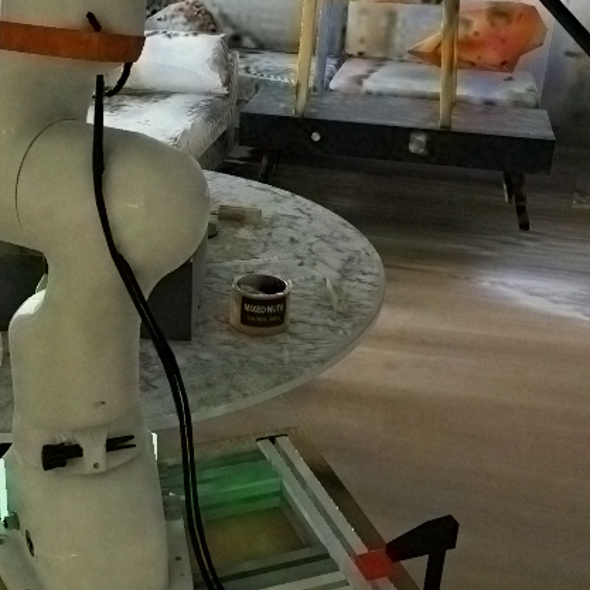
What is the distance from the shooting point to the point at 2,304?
124.7 cm

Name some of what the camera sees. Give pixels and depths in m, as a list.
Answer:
- short cylindrical container (261, 317): 1.284 m

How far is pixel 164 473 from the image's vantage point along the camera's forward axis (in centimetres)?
86.8

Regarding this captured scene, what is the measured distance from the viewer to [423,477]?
2298 mm

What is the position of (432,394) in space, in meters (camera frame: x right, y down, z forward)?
(0.385, 0.279, 2.667)

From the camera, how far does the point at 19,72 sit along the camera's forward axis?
0.699 m

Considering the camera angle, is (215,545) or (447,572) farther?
(447,572)

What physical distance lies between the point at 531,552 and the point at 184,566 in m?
1.418

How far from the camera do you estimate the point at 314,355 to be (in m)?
1.257

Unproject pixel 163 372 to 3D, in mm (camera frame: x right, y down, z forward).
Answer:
(-167, 99, 1190)

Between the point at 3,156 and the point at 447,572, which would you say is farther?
the point at 447,572

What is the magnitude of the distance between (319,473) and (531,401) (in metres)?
1.727

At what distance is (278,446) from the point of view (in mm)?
1051

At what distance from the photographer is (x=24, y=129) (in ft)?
2.369

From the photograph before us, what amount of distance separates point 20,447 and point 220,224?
0.921 metres

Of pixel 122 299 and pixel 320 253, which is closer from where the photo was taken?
pixel 122 299

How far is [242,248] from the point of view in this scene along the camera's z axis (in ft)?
5.207
